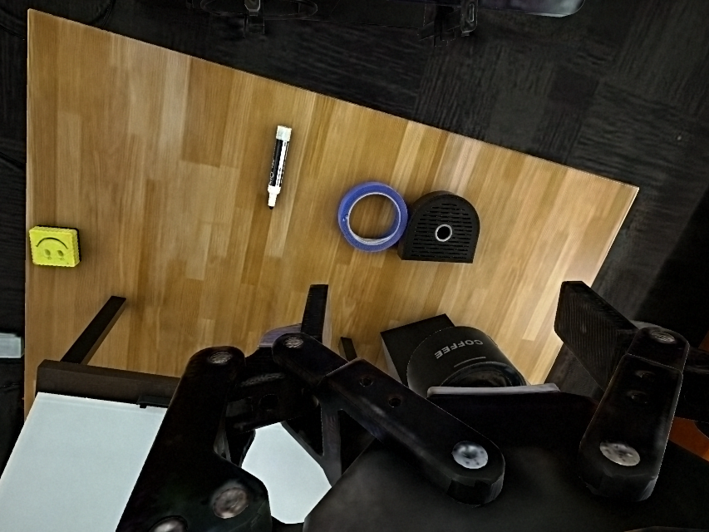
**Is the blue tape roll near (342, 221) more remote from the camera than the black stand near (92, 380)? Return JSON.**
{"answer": true}

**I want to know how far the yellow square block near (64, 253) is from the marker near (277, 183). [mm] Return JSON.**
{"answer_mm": 301}

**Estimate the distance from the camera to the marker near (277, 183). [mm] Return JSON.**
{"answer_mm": 590}

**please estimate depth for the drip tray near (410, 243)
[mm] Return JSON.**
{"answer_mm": 644}

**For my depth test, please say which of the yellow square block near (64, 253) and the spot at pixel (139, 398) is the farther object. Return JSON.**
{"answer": "yellow square block near (64, 253)"}

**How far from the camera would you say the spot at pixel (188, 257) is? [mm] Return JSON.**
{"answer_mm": 625}

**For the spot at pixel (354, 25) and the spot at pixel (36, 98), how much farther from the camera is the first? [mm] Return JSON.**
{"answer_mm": 683}

